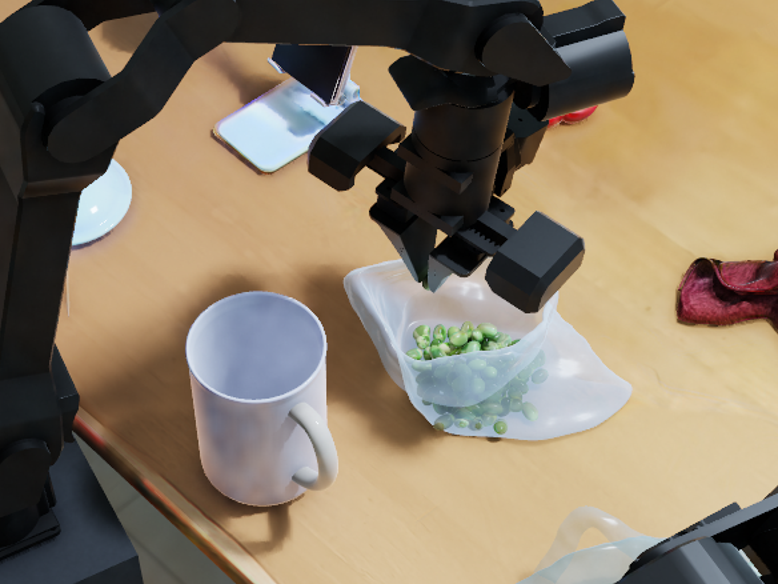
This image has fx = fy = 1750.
**Give me a length estimate for the china mug at (276, 387). Use meters. Reply in plain English.**
I'd put the china mug at (276, 387) at 0.15 metres.

**Determine whether the china mug at (276, 387) is narrower than 0.16 metres. Reply YES or NO.**
YES

**Compute the depth of the china mug at (276, 387) in camera coordinates. Use meters. Reply in plain English.**
The depth is 1.20 metres.

